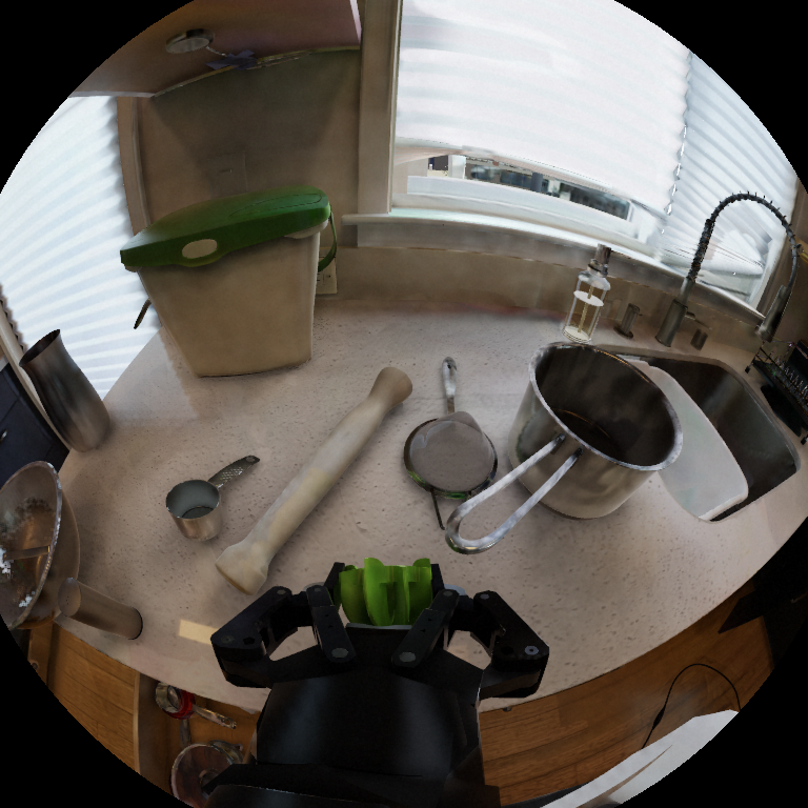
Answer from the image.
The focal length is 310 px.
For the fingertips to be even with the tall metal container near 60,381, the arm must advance 21 mm.
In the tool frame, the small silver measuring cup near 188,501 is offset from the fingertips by 196 mm left, 22 mm up and 53 mm forward.
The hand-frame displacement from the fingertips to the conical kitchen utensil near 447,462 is 50 mm right, 65 mm up and 83 mm forward.
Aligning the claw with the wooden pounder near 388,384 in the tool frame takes 5 mm left and 140 mm up.
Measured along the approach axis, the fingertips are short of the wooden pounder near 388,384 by 147 mm.
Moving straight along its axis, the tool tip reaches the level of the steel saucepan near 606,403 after 136 mm.
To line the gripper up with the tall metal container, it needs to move 409 mm left.
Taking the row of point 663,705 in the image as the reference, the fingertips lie above it.
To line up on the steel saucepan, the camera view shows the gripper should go up.
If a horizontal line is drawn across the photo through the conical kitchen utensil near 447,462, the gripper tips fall below it.
